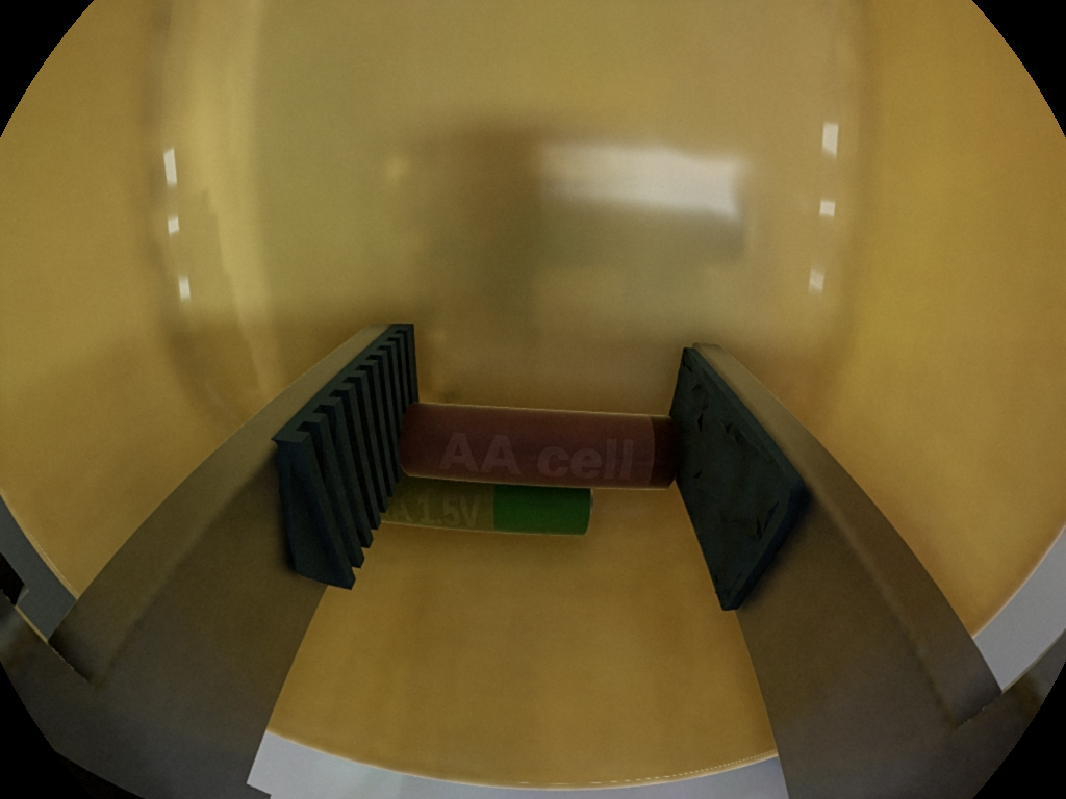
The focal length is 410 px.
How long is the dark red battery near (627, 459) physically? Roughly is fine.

0.05 m

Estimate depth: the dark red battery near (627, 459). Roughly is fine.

0.07 m

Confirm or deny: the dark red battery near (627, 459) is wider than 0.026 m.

no

